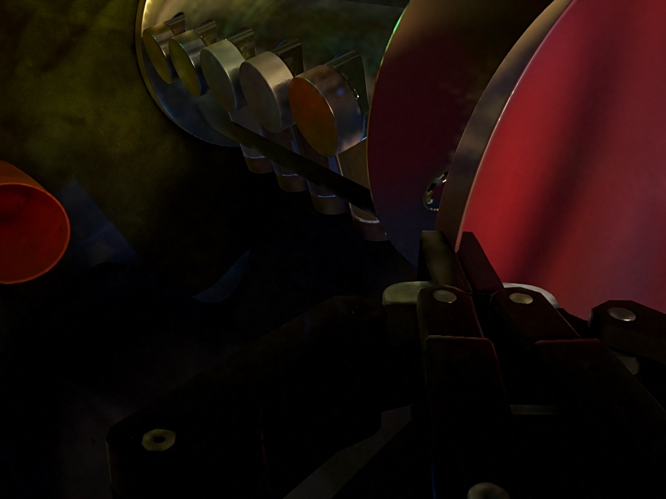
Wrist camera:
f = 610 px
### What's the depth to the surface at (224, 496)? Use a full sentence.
The surface at (224, 496) appears at a camera distance of 0.080 m.

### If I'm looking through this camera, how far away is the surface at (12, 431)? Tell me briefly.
The camera depth at the surface at (12, 431) is 0.592 m.

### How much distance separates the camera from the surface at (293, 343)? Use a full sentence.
Relative to the camera, the surface at (293, 343) sits at a depth of 0.109 m.

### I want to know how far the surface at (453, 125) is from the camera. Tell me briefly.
The surface at (453, 125) sits 0.289 m from the camera.

